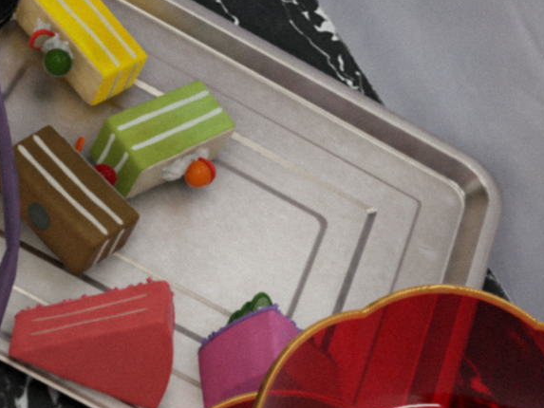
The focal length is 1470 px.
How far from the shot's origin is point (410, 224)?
79.0 centimetres

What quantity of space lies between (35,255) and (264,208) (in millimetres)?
131

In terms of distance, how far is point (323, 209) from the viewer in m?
0.77

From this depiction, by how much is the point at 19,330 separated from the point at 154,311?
6.2 cm

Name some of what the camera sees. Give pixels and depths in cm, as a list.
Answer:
- brown striped cake (89,233): 67.1 cm
- red cake slice (136,356): 63.4 cm
- yellow rectangular cake (91,43): 73.7 cm
- green striped cake (156,154): 71.2 cm

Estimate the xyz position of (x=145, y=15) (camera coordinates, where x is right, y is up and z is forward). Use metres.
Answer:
(-0.069, 0.103, 0.802)

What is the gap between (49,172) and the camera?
0.68 m

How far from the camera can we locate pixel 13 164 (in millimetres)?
427

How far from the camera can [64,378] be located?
0.64m

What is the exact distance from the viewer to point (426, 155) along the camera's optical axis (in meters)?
0.82

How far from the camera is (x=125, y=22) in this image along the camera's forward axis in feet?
2.60

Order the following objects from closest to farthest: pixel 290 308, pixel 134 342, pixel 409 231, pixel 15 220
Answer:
pixel 15 220, pixel 134 342, pixel 290 308, pixel 409 231

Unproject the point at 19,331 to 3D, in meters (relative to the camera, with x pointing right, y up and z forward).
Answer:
(-0.110, -0.056, 0.643)

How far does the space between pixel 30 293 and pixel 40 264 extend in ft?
0.06

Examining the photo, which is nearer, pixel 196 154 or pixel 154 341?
pixel 154 341

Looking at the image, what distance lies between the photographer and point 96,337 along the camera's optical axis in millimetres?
629

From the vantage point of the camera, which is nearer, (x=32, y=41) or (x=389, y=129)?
(x=32, y=41)

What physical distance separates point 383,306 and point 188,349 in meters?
0.28
